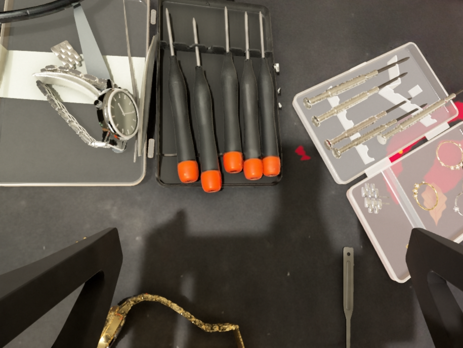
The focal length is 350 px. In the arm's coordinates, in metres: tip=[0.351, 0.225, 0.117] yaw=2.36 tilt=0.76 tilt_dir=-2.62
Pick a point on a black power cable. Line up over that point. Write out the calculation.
Black power cable: pixel (73, 0)
Spot straight below the gripper: (223, 249)
Gap right in the picture ≈ -0.091 m
Gap up in the picture ≈ 0.133 m
Picture right, in the arm's axes = (cos(yaw), sin(yaw)) = (cos(2.36), sin(2.36)) = (-0.710, 0.704)
Picture up, in the arm's axes = (-sin(yaw), cos(yaw)) = (-0.704, -0.710)
Move = gap right · picture right + gap up · picture up = -0.091 · (-0.710, 0.704) + 0.133 · (-0.704, -0.710) = (-0.029, -0.158) m
Goal = tip + move = (0.351, 0.225) + (-0.029, -0.158) = (0.322, 0.067) m
Length of the move = √((-0.029)² + (-0.158)²) = 0.161 m
Lined up already (within 0.02 m)? 0.161 ≥ 0.02, so no
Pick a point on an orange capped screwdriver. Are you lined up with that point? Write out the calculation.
Orange capped screwdriver: pixel (268, 128)
Spot straight below the gripper: (223, 249)
Gap right in the picture ≈ 0.024 m
Gap up in the picture ≈ 0.071 m
Picture right, in the arm's axes = (cos(yaw), sin(yaw)) = (cos(2.36), sin(2.36)) = (-0.710, 0.704)
Picture up, in the arm's axes = (-sin(yaw), cos(yaw)) = (-0.704, -0.710)
Move = gap right · picture right + gap up · picture up = 0.024 · (-0.710, 0.704) + 0.071 · (-0.704, -0.710) = (-0.067, -0.034) m
Goal = tip + move = (0.351, 0.225) + (-0.067, -0.034) = (0.284, 0.191) m
Length of the move = √((-0.067)² + (-0.034)²) = 0.075 m
Lined up (within 0.02 m)? 0.075 ≥ 0.02, so no
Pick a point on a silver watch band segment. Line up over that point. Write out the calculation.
Silver watch band segment: pixel (61, 50)
Spot straight below the gripper: (223, 249)
Gap right in the picture ≈ -0.097 m
Gap up in the picture ≈ 0.109 m
Picture right, in the arm's axes = (cos(yaw), sin(yaw)) = (cos(2.36), sin(2.36)) = (-0.710, 0.704)
Picture up, in the arm's axes = (-sin(yaw), cos(yaw)) = (-0.704, -0.710)
Move = gap right · picture right + gap up · picture up = -0.097 · (-0.710, 0.704) + 0.109 · (-0.704, -0.710) = (-0.008, -0.146) m
Goal = tip + move = (0.351, 0.225) + (-0.008, -0.146) = (0.343, 0.079) m
Length of the move = √((-0.008)² + (-0.146)²) = 0.146 m
Lined up already (within 0.02 m)? 0.146 ≥ 0.02, so no
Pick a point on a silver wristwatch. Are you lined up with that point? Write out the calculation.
Silver wristwatch: pixel (122, 114)
Spot straight below the gripper: (223, 249)
Gap right in the picture ≈ -0.059 m
Gap up in the picture ≈ 0.068 m
Picture right, in the arm's axes = (cos(yaw), sin(yaw)) = (cos(2.36), sin(2.36)) = (-0.710, 0.704)
Picture up, in the arm's axes = (-sin(yaw), cos(yaw)) = (-0.704, -0.710)
Move = gap right · picture right + gap up · picture up = -0.059 · (-0.710, 0.704) + 0.068 · (-0.704, -0.710) = (-0.006, -0.090) m
Goal = tip + move = (0.351, 0.225) + (-0.006, -0.090) = (0.345, 0.135) m
Length of the move = √((-0.006)² + (-0.090)²) = 0.090 m
Lined up (within 0.02 m)? 0.090 ≥ 0.02, so no
